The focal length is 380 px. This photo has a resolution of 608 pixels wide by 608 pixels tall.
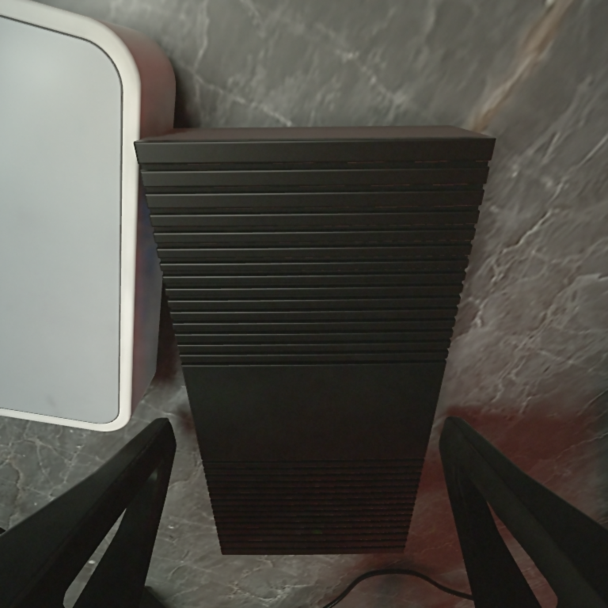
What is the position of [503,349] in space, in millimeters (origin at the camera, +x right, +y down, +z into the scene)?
(66, 15, 127)

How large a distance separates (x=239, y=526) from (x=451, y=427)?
79 millimetres

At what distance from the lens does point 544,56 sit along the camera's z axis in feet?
0.28

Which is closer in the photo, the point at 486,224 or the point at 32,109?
the point at 32,109

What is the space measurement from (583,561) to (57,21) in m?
0.13

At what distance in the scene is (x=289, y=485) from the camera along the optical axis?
12.0cm

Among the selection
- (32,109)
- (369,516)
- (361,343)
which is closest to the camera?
(32,109)

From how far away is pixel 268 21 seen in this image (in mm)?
83

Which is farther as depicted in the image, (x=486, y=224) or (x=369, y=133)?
(x=486, y=224)

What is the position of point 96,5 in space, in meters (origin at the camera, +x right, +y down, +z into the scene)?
(-0.044, -0.063, 0.081)

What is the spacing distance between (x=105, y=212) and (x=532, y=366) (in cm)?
13.6

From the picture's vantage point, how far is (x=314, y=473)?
11.8 centimetres

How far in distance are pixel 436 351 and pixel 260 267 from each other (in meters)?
0.05

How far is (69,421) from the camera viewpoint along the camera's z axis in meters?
0.11

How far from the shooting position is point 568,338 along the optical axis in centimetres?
12.5

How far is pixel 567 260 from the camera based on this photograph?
0.366 ft

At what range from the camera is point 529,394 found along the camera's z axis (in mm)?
137

